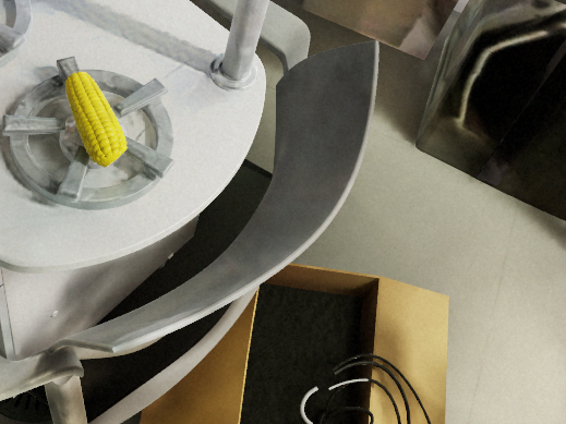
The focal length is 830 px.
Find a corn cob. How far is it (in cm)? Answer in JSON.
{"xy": [84, 96], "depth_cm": 64.2}
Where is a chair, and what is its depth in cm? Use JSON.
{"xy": [144, 337], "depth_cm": 70.9}
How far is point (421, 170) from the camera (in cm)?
181.9
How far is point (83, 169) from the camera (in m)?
0.638
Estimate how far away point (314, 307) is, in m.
1.314
